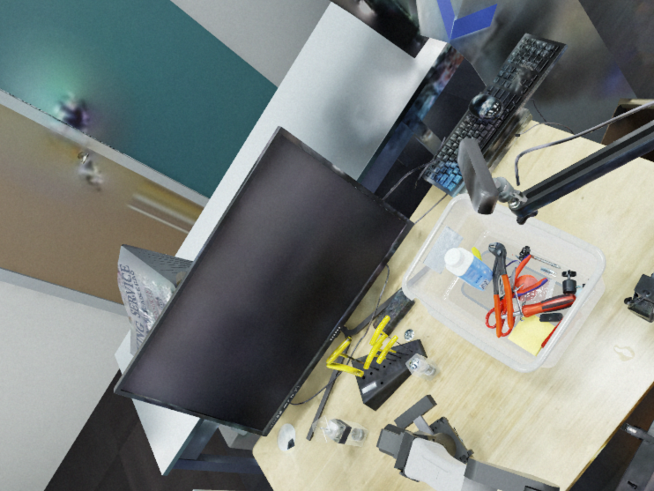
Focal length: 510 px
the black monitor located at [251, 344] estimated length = 0.72 meters
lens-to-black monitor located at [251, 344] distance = 1.29 meters
